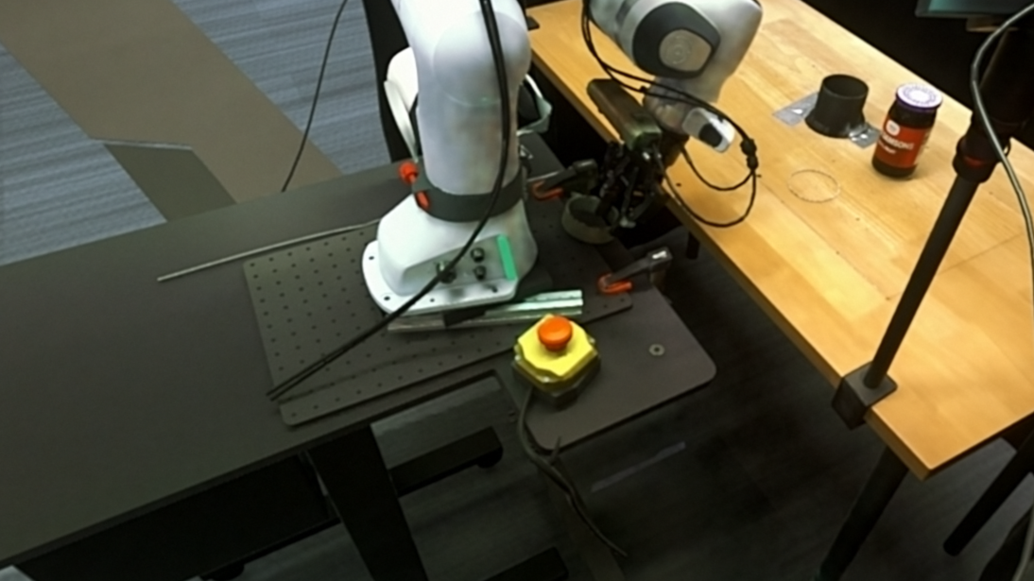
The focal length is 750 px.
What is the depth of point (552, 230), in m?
1.100
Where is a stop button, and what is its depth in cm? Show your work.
Location: (568, 352)
Edges: (523, 334), (587, 386)
Size in pixels = √((587 - 523)² + (386 - 334)²) = 82 px
True size ≈ 10.1 cm
Depth = focal length × true size / size in pixels = 750 × 10.1 / 82 = 92.4 cm
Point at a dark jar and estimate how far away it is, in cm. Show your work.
Location: (899, 153)
Edges: (889, 177), (913, 110)
Size in pixels = √((913 - 889)² + (177 - 110)²) = 71 px
True size ≈ 11.3 cm
Depth = focal length × true size / size in pixels = 750 × 11.3 / 71 = 119.4 cm
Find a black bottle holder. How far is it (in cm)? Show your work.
Location: (845, 102)
Edges: (827, 136), (854, 76)
Size in pixels = √((854 - 827)² + (136 - 76)²) = 66 px
True size ≈ 11.3 cm
Depth = focal length × true size / size in pixels = 750 × 11.3 / 66 = 128.4 cm
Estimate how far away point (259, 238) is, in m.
1.097
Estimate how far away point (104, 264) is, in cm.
105.7
